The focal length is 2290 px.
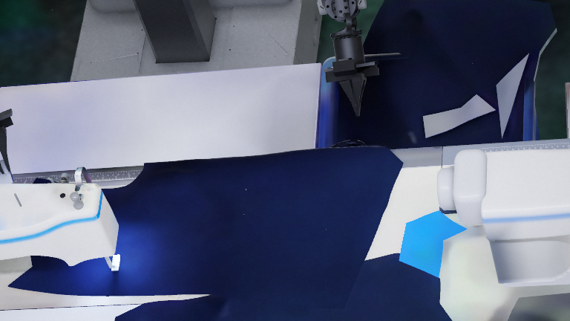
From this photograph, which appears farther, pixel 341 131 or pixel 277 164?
pixel 341 131

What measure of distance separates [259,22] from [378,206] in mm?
1010

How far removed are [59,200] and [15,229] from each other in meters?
0.090

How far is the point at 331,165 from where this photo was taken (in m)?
4.172

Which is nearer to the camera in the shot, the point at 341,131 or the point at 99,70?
the point at 341,131

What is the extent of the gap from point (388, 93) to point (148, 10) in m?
0.582

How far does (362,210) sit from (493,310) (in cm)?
32.6

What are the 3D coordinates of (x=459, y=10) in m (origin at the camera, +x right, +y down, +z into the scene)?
(0.355, -0.305, 4.664)

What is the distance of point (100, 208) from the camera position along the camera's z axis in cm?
397.2

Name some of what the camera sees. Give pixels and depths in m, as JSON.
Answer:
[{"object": "large navy fabric panel", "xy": [246, 221], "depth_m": 4.137}, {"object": "white strip", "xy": [433, 124], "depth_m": 4.554}, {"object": "sewing machine", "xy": [85, 229], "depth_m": 3.980}, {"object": "bright blue cloth", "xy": [420, 254], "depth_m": 4.023}]

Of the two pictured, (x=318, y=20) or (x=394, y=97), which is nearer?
(x=394, y=97)

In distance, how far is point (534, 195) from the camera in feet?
12.382

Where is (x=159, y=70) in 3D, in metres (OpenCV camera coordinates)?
(-0.274, -0.197, 4.990)

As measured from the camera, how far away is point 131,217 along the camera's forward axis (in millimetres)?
4198

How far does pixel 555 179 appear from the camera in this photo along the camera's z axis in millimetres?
3785

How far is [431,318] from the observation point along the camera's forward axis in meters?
3.941

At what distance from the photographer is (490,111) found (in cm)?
453.6

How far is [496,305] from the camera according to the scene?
3.932m
